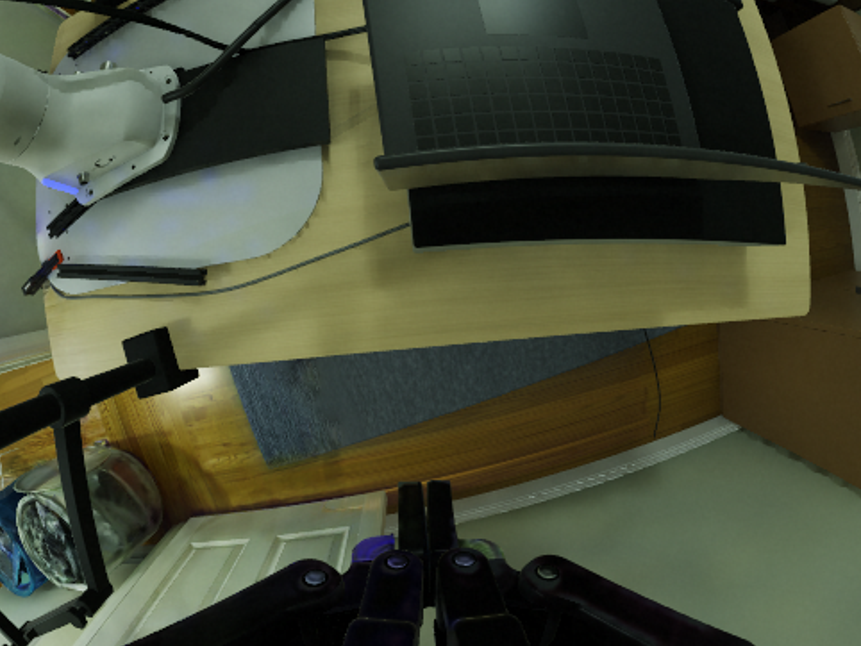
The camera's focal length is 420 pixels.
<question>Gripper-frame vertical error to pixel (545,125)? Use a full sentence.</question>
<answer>The TCP, moving up or down in gripper coordinates to center on pixel (545,125), needs to go 0.213 m up.</answer>
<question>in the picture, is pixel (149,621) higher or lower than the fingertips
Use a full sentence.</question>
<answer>In the picture, pixel (149,621) appears lower than the fingertips.</answer>
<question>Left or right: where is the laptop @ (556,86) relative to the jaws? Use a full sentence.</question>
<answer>Relative to the end effector, the laptop @ (556,86) falls on the right.</answer>
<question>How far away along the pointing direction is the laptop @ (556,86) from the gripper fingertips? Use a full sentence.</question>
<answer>The forward distance from the fingertips along the tool axis to the laptop @ (556,86) is 0.259 m.</answer>
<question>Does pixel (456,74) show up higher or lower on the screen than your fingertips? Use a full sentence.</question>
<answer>Pixel (456,74) is higher in the photo.</answer>
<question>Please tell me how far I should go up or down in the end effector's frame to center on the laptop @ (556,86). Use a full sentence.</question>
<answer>The up/down move of the end effector in its own frame that lines it up with the laptop @ (556,86) is 0.258 m up.</answer>
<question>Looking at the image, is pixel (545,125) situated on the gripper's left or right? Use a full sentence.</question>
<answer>Relative to the end effector, pixel (545,125) falls on the right.</answer>
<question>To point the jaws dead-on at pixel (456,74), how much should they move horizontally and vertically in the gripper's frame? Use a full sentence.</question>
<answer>To line the gripper up with pixel (456,74), it should move 0.040 m to the right and 0.261 m up.</answer>
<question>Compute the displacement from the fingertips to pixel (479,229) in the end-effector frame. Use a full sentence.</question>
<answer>Expressed in the hand's own frame, the displacement to pixel (479,229) is 0.061 m to the right, 0.110 m up and 0.270 m forward.</answer>
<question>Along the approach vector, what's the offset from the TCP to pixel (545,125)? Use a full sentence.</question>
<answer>In the pointing direction, the distance still to close between the jaws and pixel (545,125) is 0.257 m.</answer>
